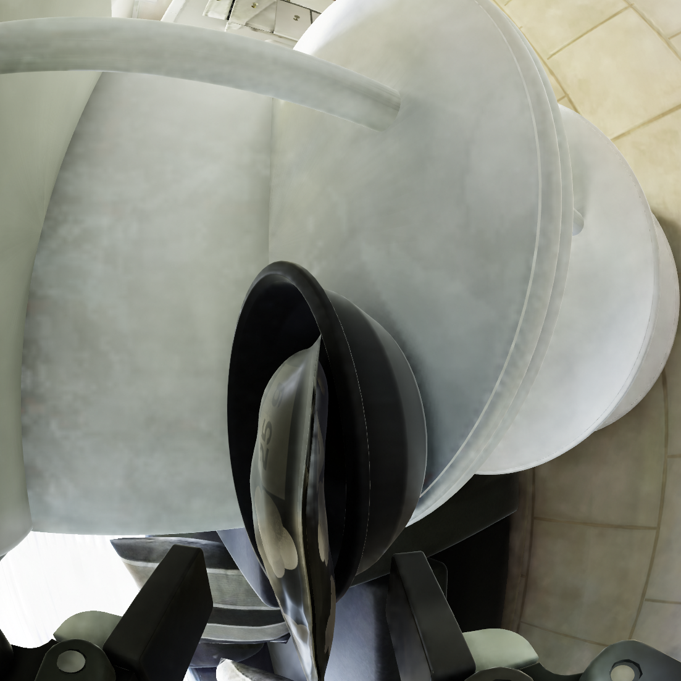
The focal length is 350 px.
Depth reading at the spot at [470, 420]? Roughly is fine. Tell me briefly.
It's 13 cm away.
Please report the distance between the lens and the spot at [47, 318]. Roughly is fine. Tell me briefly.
That's 22 cm.
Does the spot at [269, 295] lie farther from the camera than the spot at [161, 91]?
No.
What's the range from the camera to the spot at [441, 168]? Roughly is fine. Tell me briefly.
It's 14 cm away.
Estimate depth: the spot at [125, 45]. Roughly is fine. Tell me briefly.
The depth is 9 cm.
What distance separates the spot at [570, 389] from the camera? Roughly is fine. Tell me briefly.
Roughly 31 cm from the viewpoint.
